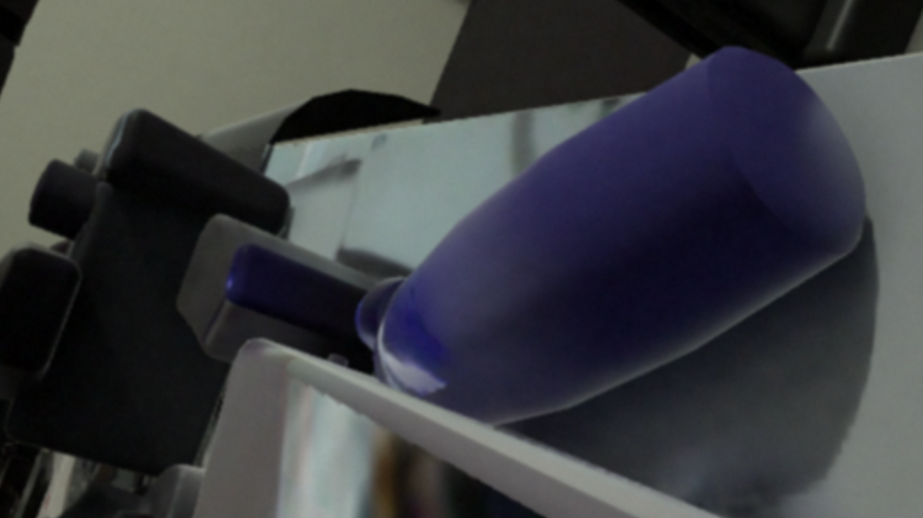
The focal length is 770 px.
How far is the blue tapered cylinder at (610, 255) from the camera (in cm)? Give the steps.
True size ≈ 2.4 cm
Edge pixels: (548, 150), (671, 359)
Apparent size = sqrt((671 - 548)^2 + (359 - 150)^2) = 243 px
Distance = focal length * true size / apparent size = 770 * 2.4 / 243 = 7.6 cm
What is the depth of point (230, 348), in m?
0.141
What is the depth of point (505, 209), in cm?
7.9
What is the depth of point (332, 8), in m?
2.031
